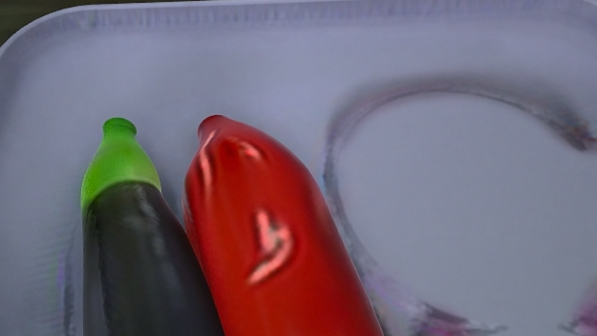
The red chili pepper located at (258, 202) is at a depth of 8 in.
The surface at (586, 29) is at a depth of 11 in.
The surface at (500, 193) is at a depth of 10 in.
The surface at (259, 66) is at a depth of 11 in.
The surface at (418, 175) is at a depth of 10 in.
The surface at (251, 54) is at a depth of 12 in.
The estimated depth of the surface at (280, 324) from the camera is 7 in.
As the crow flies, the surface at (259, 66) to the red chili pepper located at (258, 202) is 4 in.
